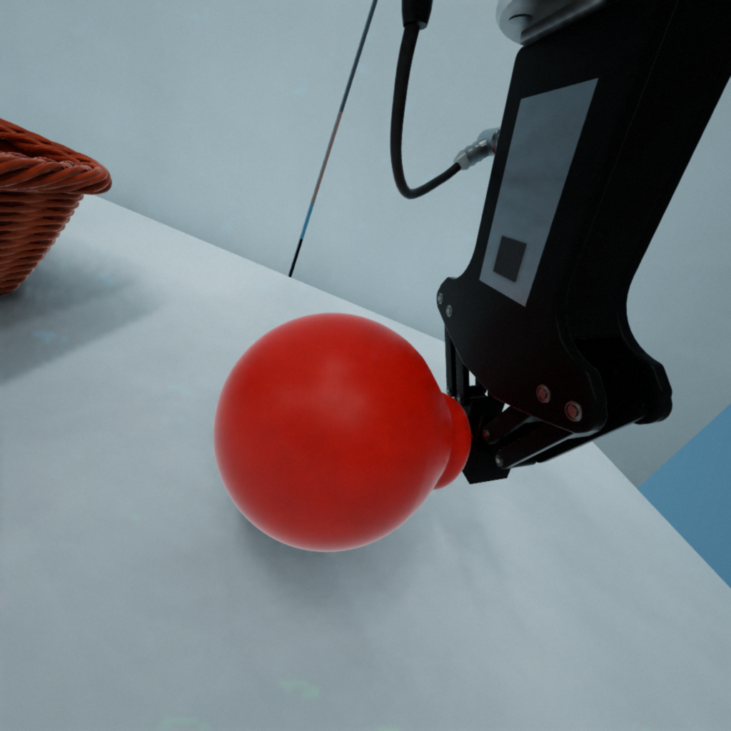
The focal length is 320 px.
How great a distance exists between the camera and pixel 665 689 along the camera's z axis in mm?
150

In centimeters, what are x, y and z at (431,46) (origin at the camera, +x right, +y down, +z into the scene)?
(7.7, -37.2, 37.3)

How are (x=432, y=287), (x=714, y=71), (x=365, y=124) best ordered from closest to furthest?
1. (x=714, y=71)
2. (x=365, y=124)
3. (x=432, y=287)

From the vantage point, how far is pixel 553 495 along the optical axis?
25.7 cm

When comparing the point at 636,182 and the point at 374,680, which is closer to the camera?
the point at 636,182

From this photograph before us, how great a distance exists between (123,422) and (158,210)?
423 mm

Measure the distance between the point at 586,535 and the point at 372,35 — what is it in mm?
542

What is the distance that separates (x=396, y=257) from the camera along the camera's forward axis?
477 millimetres

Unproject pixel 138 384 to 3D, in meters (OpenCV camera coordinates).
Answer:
(-0.128, 0.011, 0.181)

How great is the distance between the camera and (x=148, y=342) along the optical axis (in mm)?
216

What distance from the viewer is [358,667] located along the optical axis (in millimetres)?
111

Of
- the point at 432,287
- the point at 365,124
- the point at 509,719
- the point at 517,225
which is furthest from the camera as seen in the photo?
the point at 432,287

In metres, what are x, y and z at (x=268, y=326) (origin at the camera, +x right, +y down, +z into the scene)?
(-0.094, -0.038, 0.310)

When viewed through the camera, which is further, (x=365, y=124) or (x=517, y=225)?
(x=365, y=124)

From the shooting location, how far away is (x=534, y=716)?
12.0 centimetres

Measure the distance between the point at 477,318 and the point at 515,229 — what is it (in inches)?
1.28

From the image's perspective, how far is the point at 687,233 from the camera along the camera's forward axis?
0.459 m

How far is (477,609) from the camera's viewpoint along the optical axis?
14.7 cm

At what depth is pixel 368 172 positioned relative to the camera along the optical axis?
0.429 metres

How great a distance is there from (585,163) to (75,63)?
59.4cm

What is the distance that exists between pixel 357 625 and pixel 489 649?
0.195 ft

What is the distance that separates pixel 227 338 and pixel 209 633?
0.201 m
